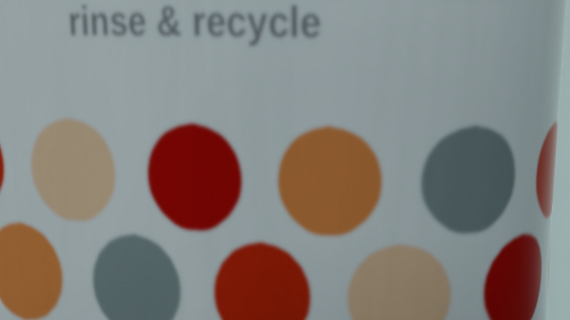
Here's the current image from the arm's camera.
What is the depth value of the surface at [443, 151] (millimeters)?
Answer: 44 mm
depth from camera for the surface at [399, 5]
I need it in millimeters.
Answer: 42 mm
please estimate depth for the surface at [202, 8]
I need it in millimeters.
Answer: 43 mm
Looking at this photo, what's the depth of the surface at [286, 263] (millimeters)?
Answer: 45 mm
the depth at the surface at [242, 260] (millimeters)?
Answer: 45 mm
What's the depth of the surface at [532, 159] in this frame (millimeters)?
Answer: 47 mm
